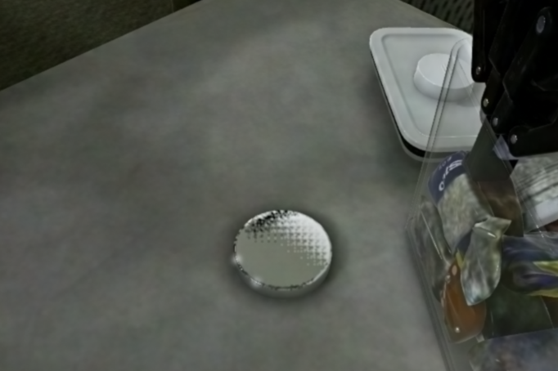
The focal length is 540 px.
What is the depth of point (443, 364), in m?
0.32
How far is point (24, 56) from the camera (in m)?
1.15
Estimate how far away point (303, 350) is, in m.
0.32
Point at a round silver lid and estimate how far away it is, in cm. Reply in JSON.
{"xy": [283, 245], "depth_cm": 35.1}
